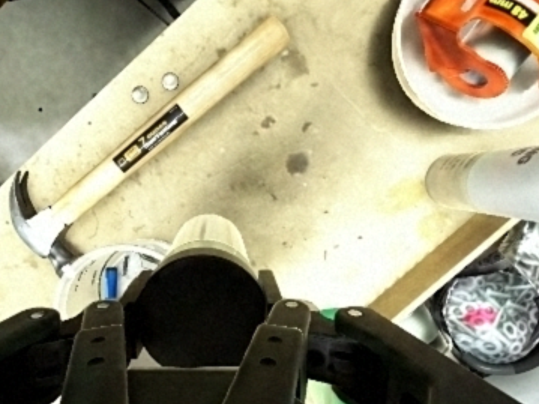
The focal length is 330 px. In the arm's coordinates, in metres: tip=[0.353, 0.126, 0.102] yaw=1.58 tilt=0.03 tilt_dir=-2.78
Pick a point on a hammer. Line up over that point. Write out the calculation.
Hammer: pixel (255, 53)
Where the gripper would land: (214, 251)
Error right in the picture: about 0.031 m
Error up in the picture: about 0.150 m
Picture right, in the arm's axes = (cos(yaw), sin(yaw)) = (cos(1.58), sin(1.58)) = (-0.009, 1.000)
Picture up, in the arm's axes = (-sin(yaw), cos(yaw)) = (-1.000, -0.009)
Move = error right * picture right + error up * picture up = 0.031 * (-0.009, 1.000) + 0.150 * (-1.000, -0.009) = (-0.150, 0.030) m
New position = tip + move = (0.353, 0.126) + (-0.150, 0.030) = (0.203, 0.156) m
Length of the move = sqrt((-0.150)^2 + 0.030^2) = 0.153 m
Lined up before moving (within 0.02 m)? 0.153 >= 0.02, so no
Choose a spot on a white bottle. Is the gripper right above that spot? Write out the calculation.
White bottle: pixel (523, 177)
Where the gripper would land: (214, 251)
Error right in the picture: about 0.187 m
Error up in the picture: about 0.049 m
Picture right, in the arm's axes = (cos(yaw), sin(yaw)) = (cos(1.58), sin(1.58)) = (-0.009, 1.000)
Picture up, in the arm's axes = (-sin(yaw), cos(yaw)) = (-1.000, -0.009)
Move = error right * picture right + error up * picture up = 0.187 * (-0.009, 1.000) + 0.049 * (-1.000, -0.009) = (-0.051, 0.187) m
New position = tip + move = (0.353, 0.126) + (-0.051, 0.187) = (0.302, 0.313) m
Length of the move = sqrt((-0.051)^2 + 0.187^2) = 0.194 m
Lined up (within 0.02 m)? 0.194 >= 0.02, so no
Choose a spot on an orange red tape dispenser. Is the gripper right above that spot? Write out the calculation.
Orange red tape dispenser: pixel (490, 27)
Where the gripper would land: (214, 251)
Error right in the picture: about 0.201 m
Error up in the picture: about 0.158 m
Picture right, in the arm's axes = (cos(yaw), sin(yaw)) = (cos(1.58), sin(1.58)) = (-0.009, 1.000)
Picture up, in the arm's axes = (-sin(yaw), cos(yaw)) = (-1.000, -0.009)
Move = error right * picture right + error up * picture up = 0.201 * (-0.009, 1.000) + 0.158 * (-1.000, -0.009) = (-0.160, 0.200) m
New position = tip + move = (0.353, 0.126) + (-0.160, 0.200) = (0.193, 0.326) m
Length of the move = sqrt((-0.160)^2 + 0.200^2) = 0.256 m
Lined up (within 0.02 m)? 0.256 >= 0.02, so no
